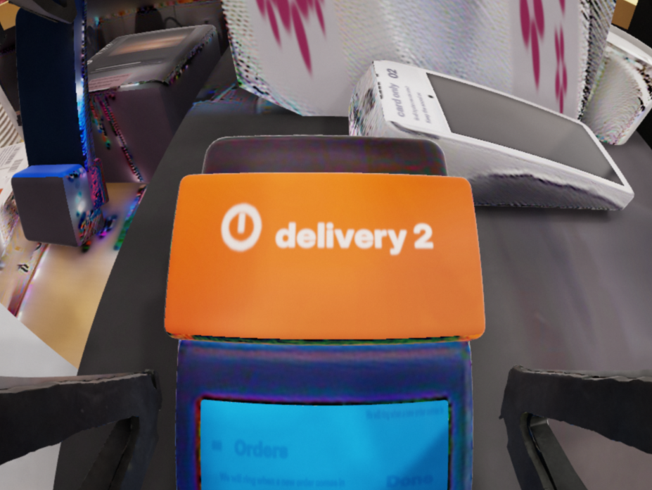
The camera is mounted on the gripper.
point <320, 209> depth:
9.2 centimetres
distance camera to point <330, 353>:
8.8 centimetres
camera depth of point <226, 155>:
10.8 centimetres
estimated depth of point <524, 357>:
13.1 centimetres
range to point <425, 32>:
17.4 centimetres
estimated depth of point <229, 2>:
15.8 centimetres
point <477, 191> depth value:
16.6 centimetres
